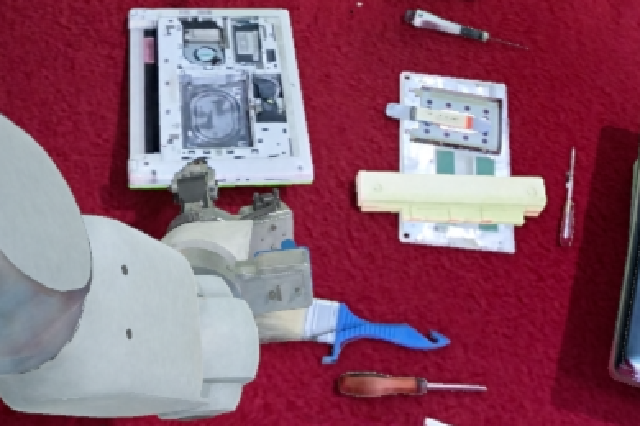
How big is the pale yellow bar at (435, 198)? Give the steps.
True size ≈ 20.0 cm
Edge pixels: (358, 196), (544, 202)
Size in pixels = √((544 - 358)² + (202 - 196)²) = 186 px
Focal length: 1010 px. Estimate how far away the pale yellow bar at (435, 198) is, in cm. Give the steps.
Depth = focal length × true size / size in pixels = 1010 × 20.0 / 186 = 108.6 cm
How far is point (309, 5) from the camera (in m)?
1.189
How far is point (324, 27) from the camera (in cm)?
117.6
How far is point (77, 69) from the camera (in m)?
1.096
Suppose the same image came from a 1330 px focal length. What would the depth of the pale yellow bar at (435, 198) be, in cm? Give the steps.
Depth = focal length × true size / size in pixels = 1330 × 20.0 / 186 = 143.0 cm
